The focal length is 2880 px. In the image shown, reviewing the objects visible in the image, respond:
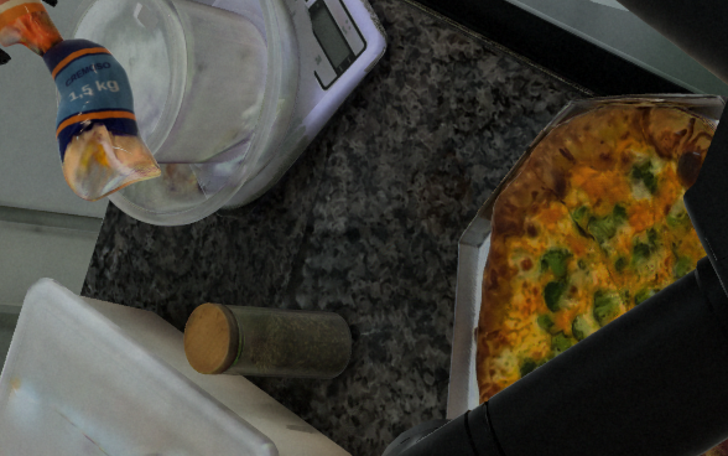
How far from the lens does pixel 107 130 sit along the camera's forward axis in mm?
2170

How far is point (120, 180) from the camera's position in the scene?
7.131ft

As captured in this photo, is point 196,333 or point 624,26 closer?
point 196,333

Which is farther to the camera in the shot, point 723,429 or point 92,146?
point 92,146

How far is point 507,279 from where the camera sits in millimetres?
2088

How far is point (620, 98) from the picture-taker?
200.8 centimetres

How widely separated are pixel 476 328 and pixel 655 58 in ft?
0.987

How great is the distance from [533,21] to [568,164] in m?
0.187

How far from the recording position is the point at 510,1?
221.4cm

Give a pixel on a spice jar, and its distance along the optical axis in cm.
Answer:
(211, 350), 216.0 cm

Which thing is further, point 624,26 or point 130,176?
point 624,26

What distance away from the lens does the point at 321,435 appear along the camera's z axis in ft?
7.357

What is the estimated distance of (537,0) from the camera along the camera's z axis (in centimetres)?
238.3

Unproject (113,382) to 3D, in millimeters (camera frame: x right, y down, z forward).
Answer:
(-197, 121, 2264)

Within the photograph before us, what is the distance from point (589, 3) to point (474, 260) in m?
0.480

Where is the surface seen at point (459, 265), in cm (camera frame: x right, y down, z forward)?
(7.0, 2.8, 210.7)

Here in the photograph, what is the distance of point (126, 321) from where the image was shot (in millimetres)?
2341

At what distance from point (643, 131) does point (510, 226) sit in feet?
0.437
